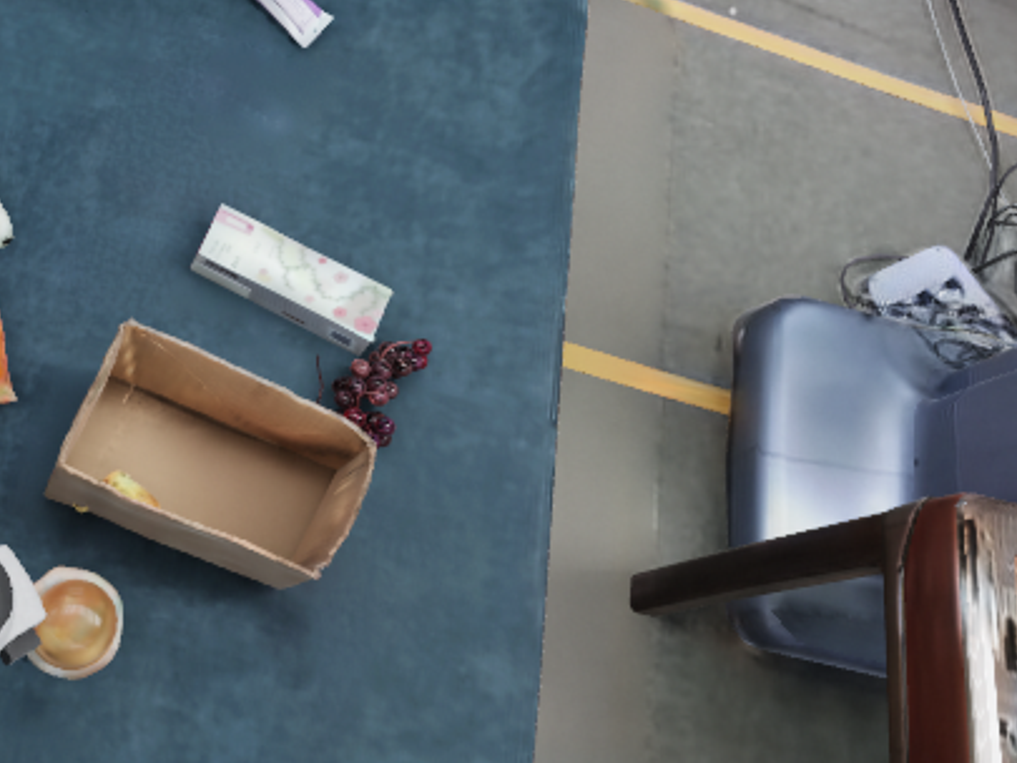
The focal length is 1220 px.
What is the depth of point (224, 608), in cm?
111.0
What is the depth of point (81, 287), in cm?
116.9
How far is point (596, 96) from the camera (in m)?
2.361
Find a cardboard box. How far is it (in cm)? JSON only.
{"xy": [274, 475], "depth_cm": 115.9}
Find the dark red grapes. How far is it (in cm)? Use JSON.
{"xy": [395, 357], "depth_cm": 122.2}
